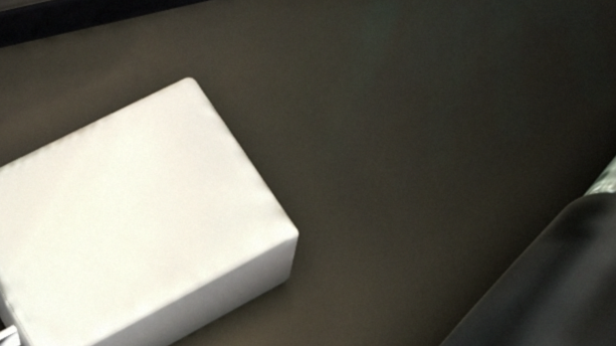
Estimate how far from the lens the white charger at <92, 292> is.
~229 mm
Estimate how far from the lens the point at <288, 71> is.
~276 mm
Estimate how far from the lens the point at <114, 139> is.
~242 mm
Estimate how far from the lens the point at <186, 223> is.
~236 mm
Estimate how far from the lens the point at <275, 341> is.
~250 mm
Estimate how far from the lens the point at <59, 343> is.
~224 mm
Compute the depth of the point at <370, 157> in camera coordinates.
~269 mm
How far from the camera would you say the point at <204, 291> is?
~235 mm
